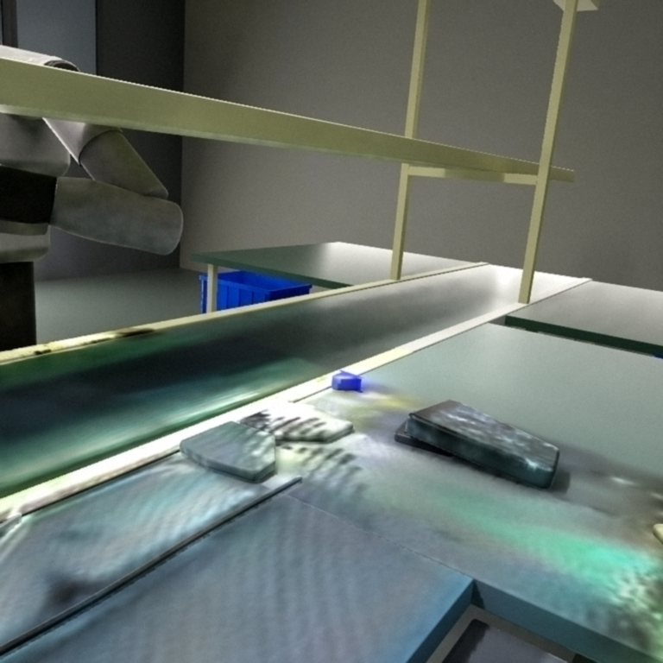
Depth of the spot at <508, 486> from the viewer, in mm?
Answer: About 793mm.
Check which of the spot at <350, 288> and the dark tapered slab located at <469, 444> is farther from the camera.
Answer: The spot at <350, 288>.
How far does the camera sit from the flat polygonal slab located at <227, 446>, in mm?
Answer: About 800mm.
What's the camera depth reading for the spot at <536, 317>, in mm?
Answer: About 1858mm.
Could you tell me how far apart the dark tapered slab located at <469, 444> and the flat polygonal slab located at <227, 446> really are, in mm?
Answer: About 315mm.
